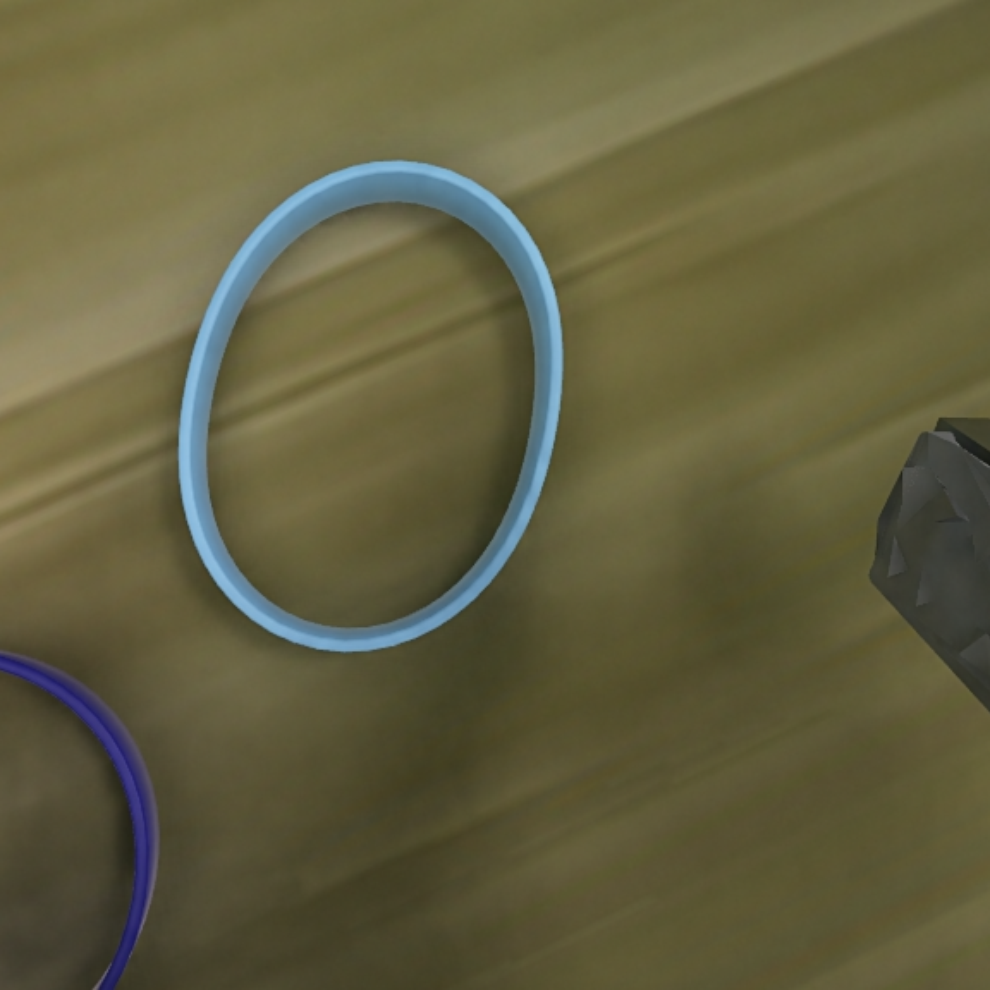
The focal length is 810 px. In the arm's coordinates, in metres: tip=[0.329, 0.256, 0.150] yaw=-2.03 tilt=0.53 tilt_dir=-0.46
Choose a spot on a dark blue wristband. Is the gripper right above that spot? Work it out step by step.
Dark blue wristband: at (102, 719)
Spot straight below the gripper: (383, 502)
Gap right in the image ≈ -0.040 m
Gap up in the image ≈ -0.032 m
Image right, in the arm's axes = (cos(yaw), sin(yaw)) = (cos(-2.03), sin(-2.03)) = (-0.443, -0.896)
Image up, in the arm's axes = (-sin(yaw), cos(yaw)) = (0.896, -0.443)
Move = gap right × image right + gap up × image up = -0.040 × (-0.443, -0.896) + (-0.032) × (0.896, -0.443) = (-0.011, 0.050) m
Goal = tip + move = (0.329, 0.256) + (-0.011, 0.050) = (0.318, 0.306) m
Length of the move = √((-0.011)² + 0.050²) = 0.051 m
Lined up (within 0.02 m)? 0.051 ≥ 0.02, so no
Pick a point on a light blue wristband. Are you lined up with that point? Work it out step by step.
Light blue wristband: at (514, 250)
Spot straight below the gripper: (383, 502)
Gap right in the image ≈ 0.019 m
Gap up in the image ≈ 0.038 m
Image right, in the arm's axes = (cos(yaw), sin(yaw)) = (cos(-2.03), sin(-2.03)) = (-0.443, -0.896)
Image up, in the arm's axes = (-sin(yaw), cos(yaw)) = (0.896, -0.443)
Move = gap right × image right + gap up × image up = 0.019 × (-0.443, -0.896) + 0.038 × (0.896, -0.443) = (0.026, -0.034) m
Goal = tip + move = (0.329, 0.256) + (0.026, -0.034) = (0.355, 0.222) m
Length of the move = √(0.026² + (-0.034)²) = 0.043 m
Lined up (within 0.02 m)? 0.043 ≥ 0.02, so no
